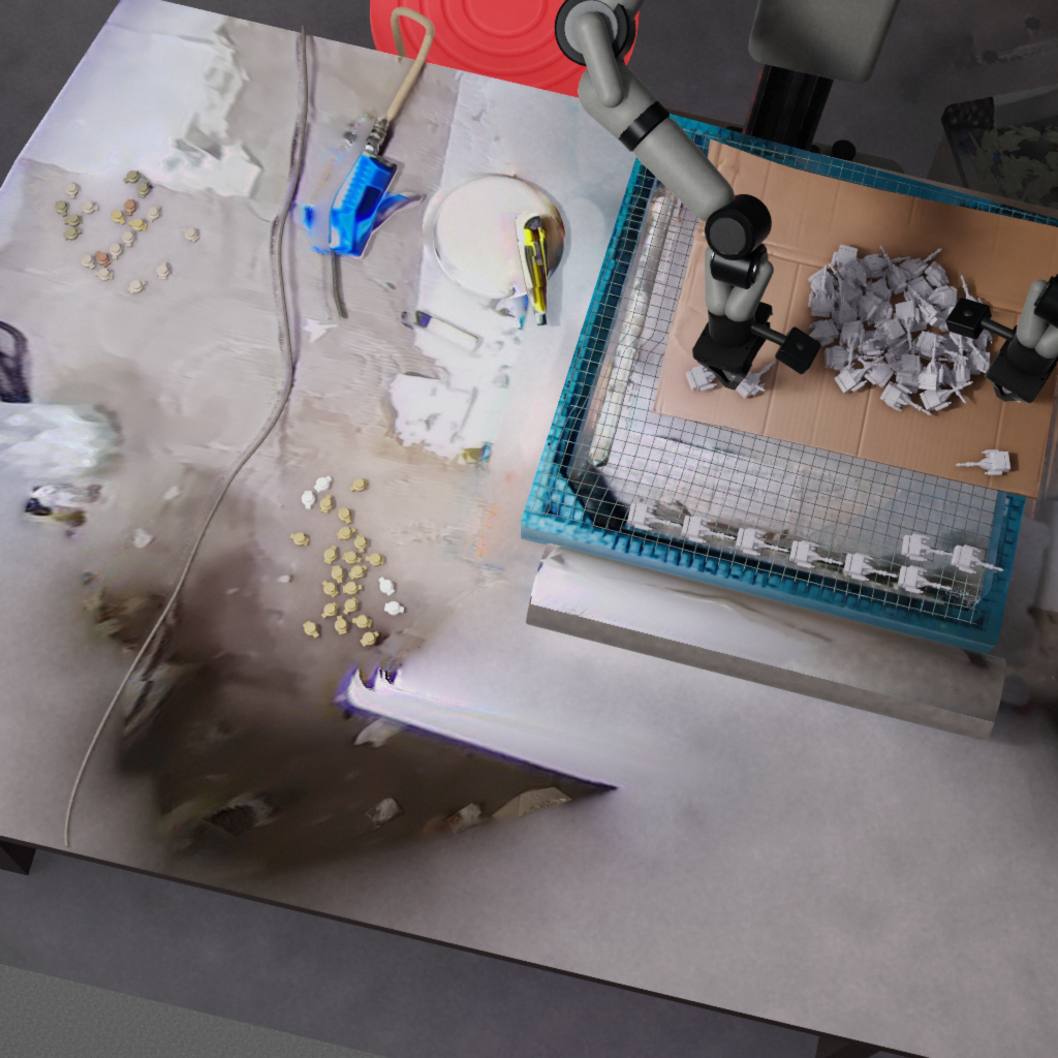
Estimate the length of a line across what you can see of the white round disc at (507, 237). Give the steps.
Physical size ≈ 17.6 cm
Endpoints: (433, 237), (565, 237)
Apparent size = 565 - 433 = 132 px
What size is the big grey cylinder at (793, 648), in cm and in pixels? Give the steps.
Physical size ≈ 58.3 cm
Endpoints: (534, 583), (1000, 701)
Apparent size = sqrt((1000 - 534)^2 + (701 - 583)^2) = 481 px
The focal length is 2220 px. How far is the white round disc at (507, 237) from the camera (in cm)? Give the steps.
Distance from the camera = focal length * physical size / apparent size = 2220 * 17.6 / 132 = 296.0 cm
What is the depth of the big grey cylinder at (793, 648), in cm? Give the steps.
Distance from the camera = focal length * physical size / apparent size = 2220 * 58.3 / 481 = 269.1 cm
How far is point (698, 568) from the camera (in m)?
2.79
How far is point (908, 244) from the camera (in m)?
2.94
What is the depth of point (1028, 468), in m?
2.84
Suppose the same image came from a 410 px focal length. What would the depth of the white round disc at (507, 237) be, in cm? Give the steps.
Distance from the camera = focal length * physical size / apparent size = 410 * 17.6 / 132 = 54.7 cm
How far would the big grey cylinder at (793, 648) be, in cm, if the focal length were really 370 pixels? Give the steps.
Distance from the camera = focal length * physical size / apparent size = 370 * 58.3 / 481 = 44.8 cm
